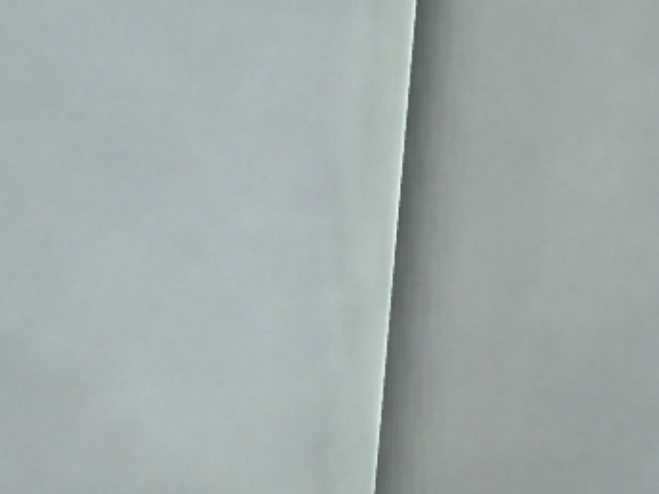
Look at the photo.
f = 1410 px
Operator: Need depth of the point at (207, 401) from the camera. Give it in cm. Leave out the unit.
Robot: 7
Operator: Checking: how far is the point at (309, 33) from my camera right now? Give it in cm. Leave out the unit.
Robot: 6
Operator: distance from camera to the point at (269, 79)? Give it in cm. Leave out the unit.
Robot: 6
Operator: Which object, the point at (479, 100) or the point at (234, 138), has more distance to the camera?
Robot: point at (479, 100)
